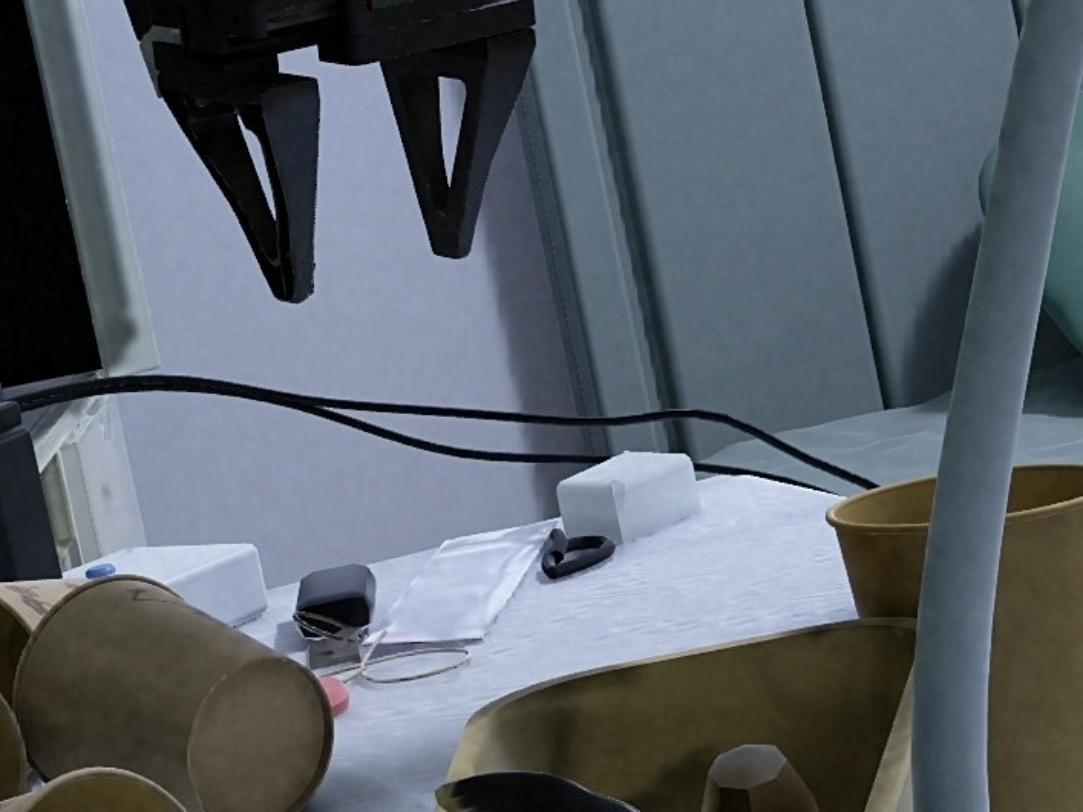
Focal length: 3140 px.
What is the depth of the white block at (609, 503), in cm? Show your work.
Physical span ≈ 5.5 cm
Edge pixels: (563, 525), (692, 467)
Span in pixels = √((692 − 563)² + (525 − 467)²) = 141 px
Depth = focal length × physical span / span in pixels = 3140 × 5.5 / 141 = 122.5 cm
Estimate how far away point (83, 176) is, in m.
2.492
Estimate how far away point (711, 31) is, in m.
2.921
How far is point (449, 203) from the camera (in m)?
0.974
